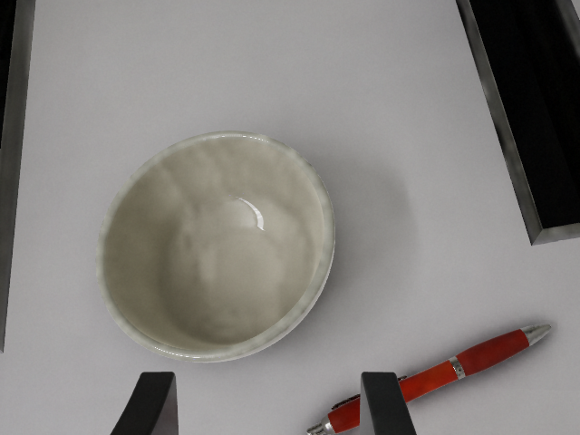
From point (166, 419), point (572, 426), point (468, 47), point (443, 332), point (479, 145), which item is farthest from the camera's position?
point (468, 47)

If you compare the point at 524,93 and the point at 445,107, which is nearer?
the point at 445,107

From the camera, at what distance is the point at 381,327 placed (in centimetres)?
35.0

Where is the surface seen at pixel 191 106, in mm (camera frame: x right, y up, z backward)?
(-70, 79, -443)

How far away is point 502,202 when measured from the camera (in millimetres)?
365

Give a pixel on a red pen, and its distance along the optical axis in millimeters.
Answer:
(502, 348), 319 millimeters

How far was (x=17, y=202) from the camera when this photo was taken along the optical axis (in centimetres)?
43.9

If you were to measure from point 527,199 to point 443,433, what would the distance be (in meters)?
0.142

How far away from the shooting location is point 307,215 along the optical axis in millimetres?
355

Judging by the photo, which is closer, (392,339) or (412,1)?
(392,339)

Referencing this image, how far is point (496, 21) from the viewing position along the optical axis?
2.435 ft

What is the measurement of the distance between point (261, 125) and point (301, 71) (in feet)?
0.164

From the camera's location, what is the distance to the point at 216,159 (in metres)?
0.365

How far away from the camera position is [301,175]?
1.113 ft

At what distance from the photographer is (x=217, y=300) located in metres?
0.369

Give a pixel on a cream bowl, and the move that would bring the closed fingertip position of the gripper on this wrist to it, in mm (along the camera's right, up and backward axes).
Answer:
[228,211], offset (-34, 46, -252)

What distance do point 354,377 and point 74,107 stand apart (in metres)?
0.289

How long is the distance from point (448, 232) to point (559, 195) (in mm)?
519

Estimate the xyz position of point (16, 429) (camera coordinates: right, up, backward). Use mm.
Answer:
(-163, -126, -369)
